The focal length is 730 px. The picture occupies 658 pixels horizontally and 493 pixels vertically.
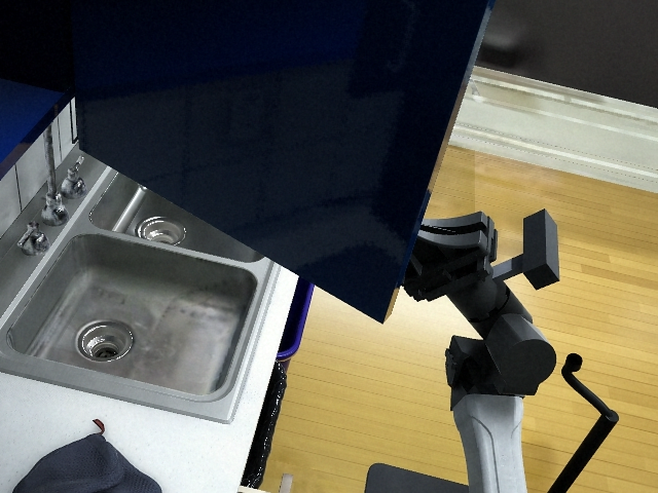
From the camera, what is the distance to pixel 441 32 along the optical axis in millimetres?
565

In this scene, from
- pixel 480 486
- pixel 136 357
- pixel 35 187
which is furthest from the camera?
pixel 35 187

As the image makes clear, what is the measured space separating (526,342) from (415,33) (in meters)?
0.32

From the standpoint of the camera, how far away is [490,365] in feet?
2.51

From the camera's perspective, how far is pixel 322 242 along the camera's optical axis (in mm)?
748

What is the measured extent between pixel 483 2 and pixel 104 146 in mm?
502

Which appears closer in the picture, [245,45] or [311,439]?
[245,45]

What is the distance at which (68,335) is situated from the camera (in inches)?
61.10

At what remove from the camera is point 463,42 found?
56.0cm

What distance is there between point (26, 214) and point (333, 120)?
3.857 ft

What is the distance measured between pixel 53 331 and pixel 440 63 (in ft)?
3.99

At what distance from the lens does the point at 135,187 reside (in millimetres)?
1926

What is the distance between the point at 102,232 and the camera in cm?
162.6

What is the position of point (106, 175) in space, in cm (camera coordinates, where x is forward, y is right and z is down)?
(177.7, -53.9, -17.3)

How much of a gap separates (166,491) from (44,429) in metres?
0.24

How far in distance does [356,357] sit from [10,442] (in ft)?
5.00

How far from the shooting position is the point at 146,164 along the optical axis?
2.746 ft

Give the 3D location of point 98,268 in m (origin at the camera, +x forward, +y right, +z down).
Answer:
(1.675, -0.527, 0.050)

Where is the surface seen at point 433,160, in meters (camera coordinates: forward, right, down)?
(0.627, 0.089, -0.073)

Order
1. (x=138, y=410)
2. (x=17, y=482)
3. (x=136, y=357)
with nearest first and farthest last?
(x=17, y=482), (x=138, y=410), (x=136, y=357)

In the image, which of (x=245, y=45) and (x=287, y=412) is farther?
(x=287, y=412)

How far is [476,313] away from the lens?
2.517 ft

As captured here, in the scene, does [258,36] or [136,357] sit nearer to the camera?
[258,36]
